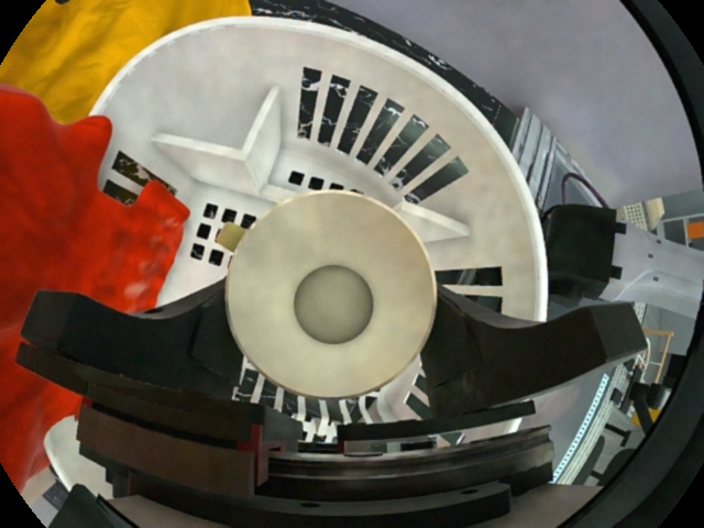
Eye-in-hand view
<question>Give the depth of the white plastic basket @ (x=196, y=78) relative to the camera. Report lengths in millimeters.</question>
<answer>157</answer>
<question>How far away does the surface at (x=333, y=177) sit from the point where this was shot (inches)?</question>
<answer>11.3</answer>
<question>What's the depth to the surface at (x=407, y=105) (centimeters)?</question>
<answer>17.2</answer>
